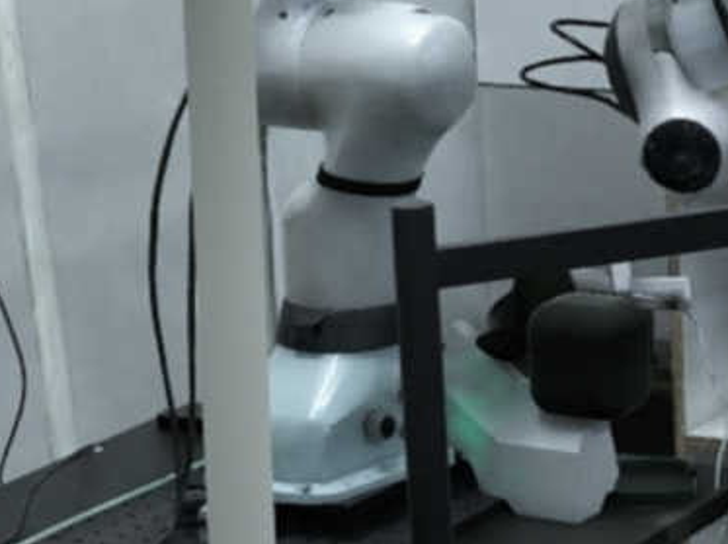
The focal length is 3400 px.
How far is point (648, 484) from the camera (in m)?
2.928
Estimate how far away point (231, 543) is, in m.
1.660
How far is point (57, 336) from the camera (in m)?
3.556
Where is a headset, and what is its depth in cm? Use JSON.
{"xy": [598, 344], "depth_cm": 278.6}
